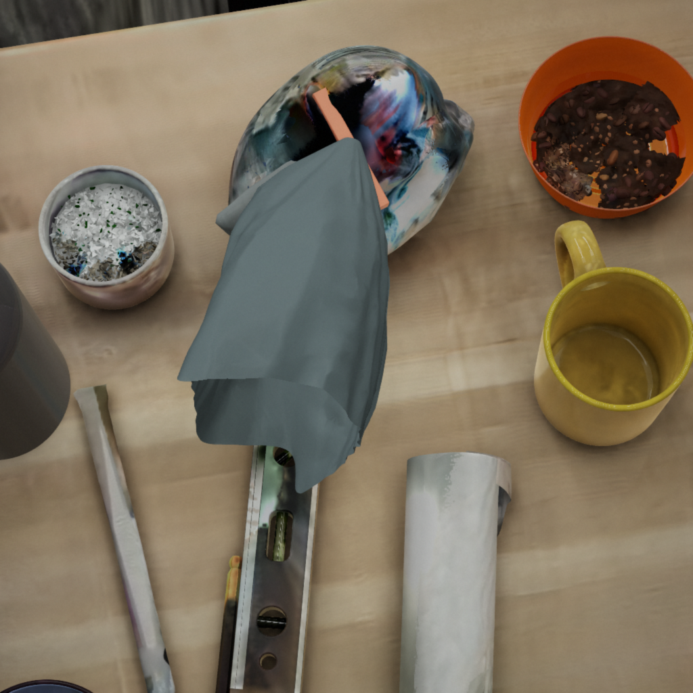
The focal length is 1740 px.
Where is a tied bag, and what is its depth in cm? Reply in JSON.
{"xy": [346, 112], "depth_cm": 102.7}
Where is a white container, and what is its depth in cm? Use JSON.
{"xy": [92, 248], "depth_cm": 108.6}
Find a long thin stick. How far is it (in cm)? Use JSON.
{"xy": [145, 618], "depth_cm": 104.9}
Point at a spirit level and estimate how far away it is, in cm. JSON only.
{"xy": [291, 585], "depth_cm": 105.0}
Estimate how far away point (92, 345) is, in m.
1.112
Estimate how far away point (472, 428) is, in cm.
109.2
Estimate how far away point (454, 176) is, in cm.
106.6
